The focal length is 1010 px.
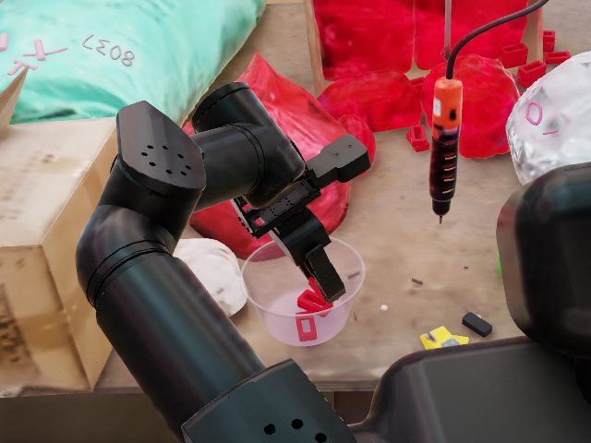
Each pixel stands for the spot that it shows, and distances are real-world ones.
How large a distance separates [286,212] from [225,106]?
0.642 feet

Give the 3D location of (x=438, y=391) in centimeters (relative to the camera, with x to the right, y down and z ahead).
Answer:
(9.5, 11.3, 67.3)

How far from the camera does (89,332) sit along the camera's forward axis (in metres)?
1.300

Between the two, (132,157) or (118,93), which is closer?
(132,157)

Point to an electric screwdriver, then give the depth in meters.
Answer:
[439,177], 1.344 meters

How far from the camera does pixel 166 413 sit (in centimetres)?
72.6

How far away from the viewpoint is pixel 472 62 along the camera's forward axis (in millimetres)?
1642

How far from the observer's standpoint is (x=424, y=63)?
5.989ft

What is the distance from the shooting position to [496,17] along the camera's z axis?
70.17 inches

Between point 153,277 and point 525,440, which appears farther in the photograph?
point 153,277

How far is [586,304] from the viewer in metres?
0.584

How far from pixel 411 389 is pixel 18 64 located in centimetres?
105.7

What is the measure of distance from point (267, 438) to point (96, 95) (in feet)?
3.315

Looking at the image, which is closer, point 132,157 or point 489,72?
point 132,157

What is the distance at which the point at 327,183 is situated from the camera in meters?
1.237

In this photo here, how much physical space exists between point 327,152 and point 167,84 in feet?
1.568

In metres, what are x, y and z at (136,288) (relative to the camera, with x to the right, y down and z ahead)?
(-0.120, 0.050, 0.764)

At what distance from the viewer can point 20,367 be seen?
129.4 centimetres
